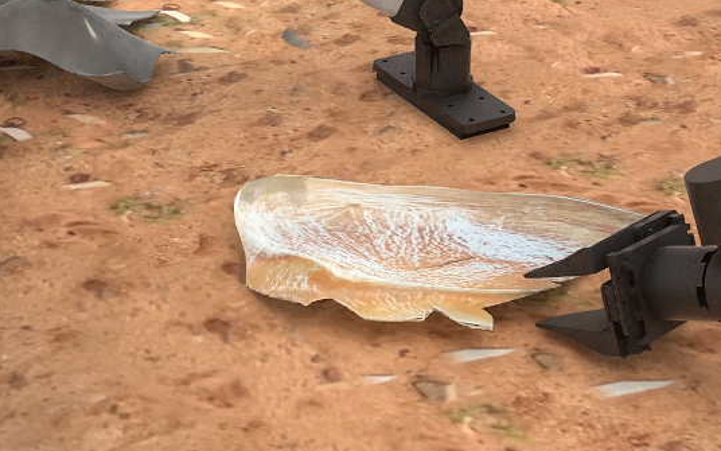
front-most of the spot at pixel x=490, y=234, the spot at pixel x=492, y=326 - the spot at pixel x=492, y=326
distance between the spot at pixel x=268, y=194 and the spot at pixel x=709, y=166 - 415 mm
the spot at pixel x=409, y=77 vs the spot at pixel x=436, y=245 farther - the spot at pixel x=409, y=77
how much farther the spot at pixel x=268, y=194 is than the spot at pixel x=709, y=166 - 247 mm
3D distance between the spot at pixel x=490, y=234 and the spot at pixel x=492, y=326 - 178 mm
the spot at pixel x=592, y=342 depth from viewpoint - 962 mm
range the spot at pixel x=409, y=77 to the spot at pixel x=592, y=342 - 522 mm
